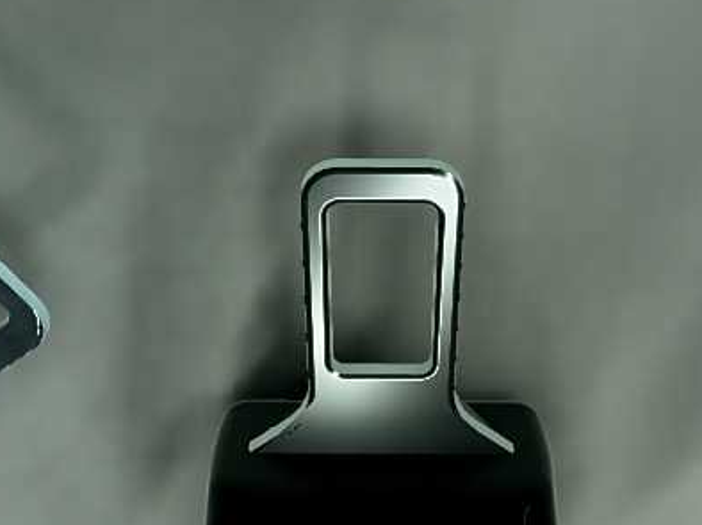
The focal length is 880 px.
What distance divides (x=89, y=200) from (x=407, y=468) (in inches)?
2.16

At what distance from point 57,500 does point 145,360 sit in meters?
0.03

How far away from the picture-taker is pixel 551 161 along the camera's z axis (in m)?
0.11

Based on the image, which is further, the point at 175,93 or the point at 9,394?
the point at 9,394

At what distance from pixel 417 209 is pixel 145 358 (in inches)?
1.82

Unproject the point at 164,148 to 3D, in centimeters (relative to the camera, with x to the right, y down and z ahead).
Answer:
(-2.4, -1.4, 11.5)

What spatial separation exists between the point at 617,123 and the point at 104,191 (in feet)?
0.22

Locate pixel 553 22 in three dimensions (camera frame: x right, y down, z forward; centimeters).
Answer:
(2.4, -2.8, 10.6)

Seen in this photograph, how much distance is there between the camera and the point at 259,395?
0.13 m

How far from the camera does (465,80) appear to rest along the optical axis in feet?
0.36

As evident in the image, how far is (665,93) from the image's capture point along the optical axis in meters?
0.11

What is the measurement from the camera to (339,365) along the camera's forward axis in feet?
0.37

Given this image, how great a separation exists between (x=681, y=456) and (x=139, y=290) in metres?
0.09

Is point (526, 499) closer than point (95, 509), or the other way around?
point (526, 499)

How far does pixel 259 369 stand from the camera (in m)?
0.13

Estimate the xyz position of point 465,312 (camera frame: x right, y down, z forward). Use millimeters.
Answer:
(16, 7, 125)

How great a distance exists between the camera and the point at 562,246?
119 mm

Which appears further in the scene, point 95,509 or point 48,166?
point 95,509

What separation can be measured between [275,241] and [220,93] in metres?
0.02

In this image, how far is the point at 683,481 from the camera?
0.14 m

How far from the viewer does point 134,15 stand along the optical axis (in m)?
0.11
